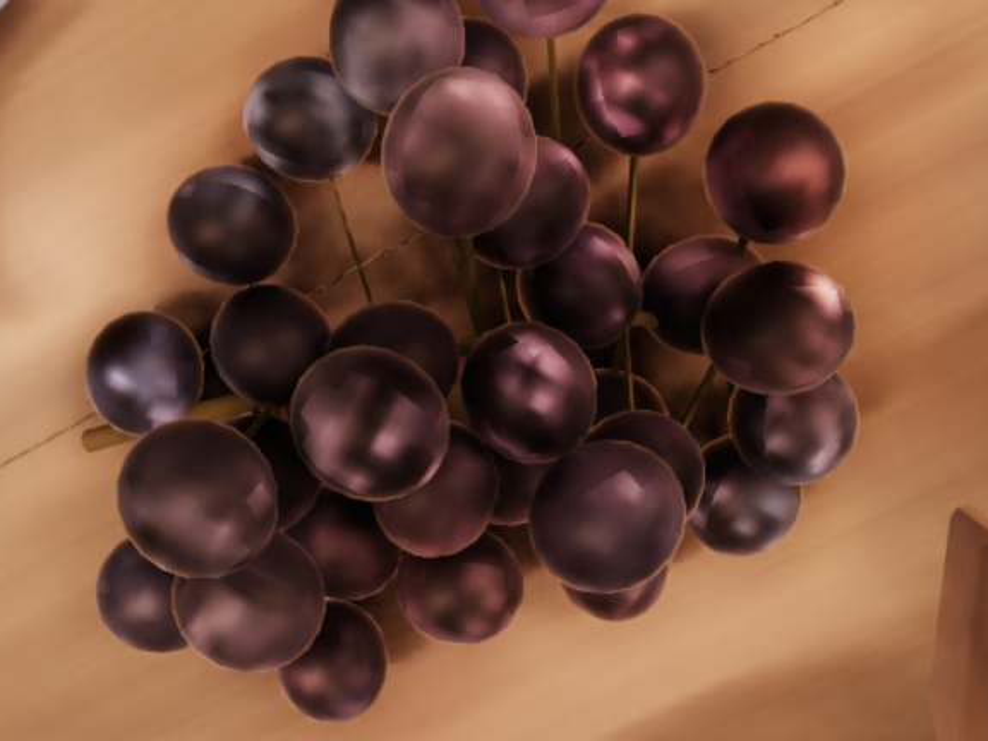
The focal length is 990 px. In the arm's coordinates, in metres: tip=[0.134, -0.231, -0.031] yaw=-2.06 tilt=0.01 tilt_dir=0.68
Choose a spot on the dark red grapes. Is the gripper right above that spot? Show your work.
Dark red grapes: at (246, 563)
Where the gripper would land: (402, 463)
Gap right in the picture ≈ -0.020 m
Gap up in the picture ≈ -0.006 m
Picture right, in the arm's axes = (cos(yaw), sin(yaw)) = (cos(-2.06), sin(-2.06)) = (-0.470, -0.883)
Picture up, in the arm's axes = (-sin(yaw), cos(yaw)) = (0.883, -0.470)
Move = gap right × picture right + gap up × picture up = -0.020 × (-0.470, -0.883) + (-0.006) × (0.883, -0.470) = (0.004, 0.020) m
Target = tip + move = (0.134, -0.231) + (0.004, 0.020) = (0.138, -0.211) m
Distance to move = √(0.004² + 0.020²) = 0.02040 m
Lined up (within 0.02 m)? 0.02040 ≥ 0.02, so no
